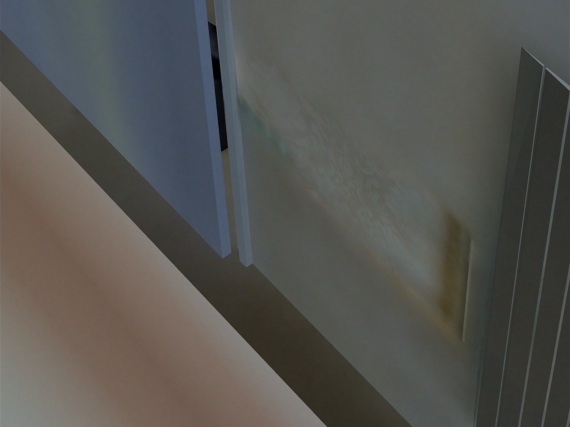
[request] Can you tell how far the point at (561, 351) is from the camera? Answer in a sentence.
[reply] I'd estimate 384 centimetres.
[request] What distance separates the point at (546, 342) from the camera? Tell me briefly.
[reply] Approximately 388 centimetres.
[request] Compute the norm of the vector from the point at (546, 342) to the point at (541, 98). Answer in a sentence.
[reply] I'd say 76 centimetres.
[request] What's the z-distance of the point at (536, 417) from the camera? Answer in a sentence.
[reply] Its depth is about 415 centimetres.
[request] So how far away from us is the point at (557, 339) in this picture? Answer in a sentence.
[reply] That's 384 centimetres.
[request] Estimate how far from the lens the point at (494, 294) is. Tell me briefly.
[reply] 399 centimetres or so.
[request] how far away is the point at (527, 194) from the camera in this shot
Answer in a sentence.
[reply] I'd estimate 361 centimetres.
